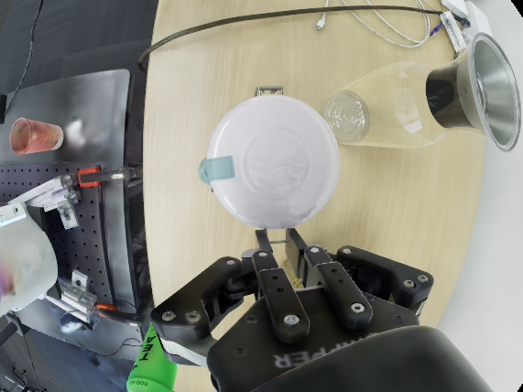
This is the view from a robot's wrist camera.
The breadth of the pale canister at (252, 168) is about 91 millimetres.
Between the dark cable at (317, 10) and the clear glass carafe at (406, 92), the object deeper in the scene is the dark cable.
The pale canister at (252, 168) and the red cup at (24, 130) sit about 369 millimetres from each other.
